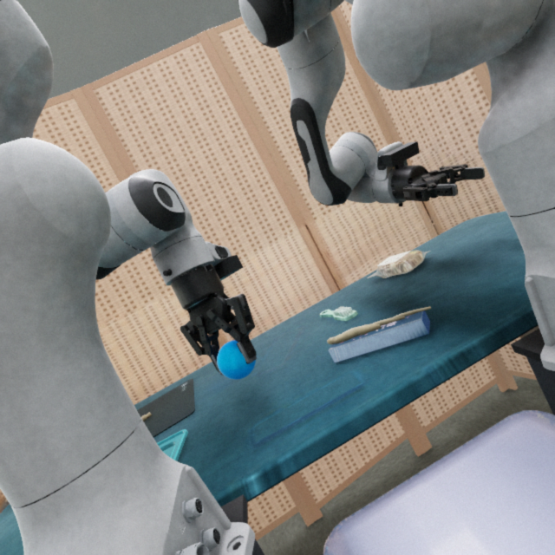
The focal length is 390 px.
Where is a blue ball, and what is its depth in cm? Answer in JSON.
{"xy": [236, 365], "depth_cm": 60.3}
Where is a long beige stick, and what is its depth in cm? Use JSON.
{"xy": [350, 336], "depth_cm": 63.6}
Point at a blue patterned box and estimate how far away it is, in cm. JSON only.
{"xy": [421, 320], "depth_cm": 56.8}
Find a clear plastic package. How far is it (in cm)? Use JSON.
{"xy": [391, 264], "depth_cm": 100.7}
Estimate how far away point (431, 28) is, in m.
0.280
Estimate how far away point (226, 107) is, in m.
1.349
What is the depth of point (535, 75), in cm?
32.9
